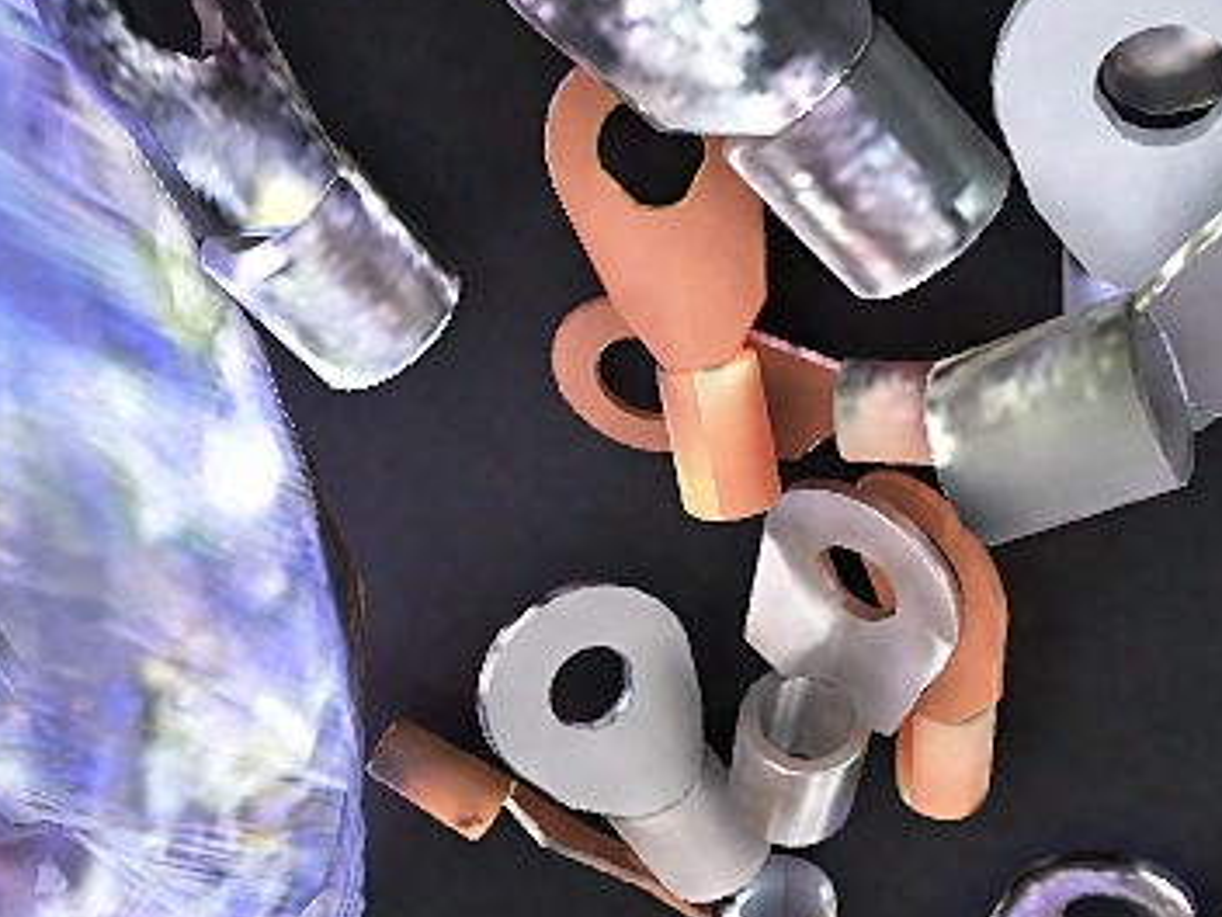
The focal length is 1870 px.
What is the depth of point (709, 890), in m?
0.199
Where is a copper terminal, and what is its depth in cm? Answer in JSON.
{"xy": [696, 328], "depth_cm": 14.8}
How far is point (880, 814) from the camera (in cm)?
20.9
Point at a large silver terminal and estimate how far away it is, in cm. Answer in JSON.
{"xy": [831, 133], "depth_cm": 12.8}
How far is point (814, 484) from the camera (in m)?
0.164
